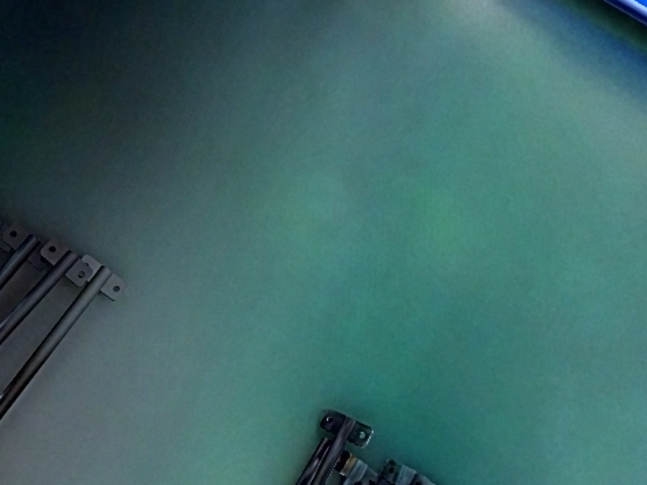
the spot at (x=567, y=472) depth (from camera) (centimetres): 39.3
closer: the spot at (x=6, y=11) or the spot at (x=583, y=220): spot at (x=6, y=11)
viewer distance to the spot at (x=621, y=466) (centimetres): 40.2
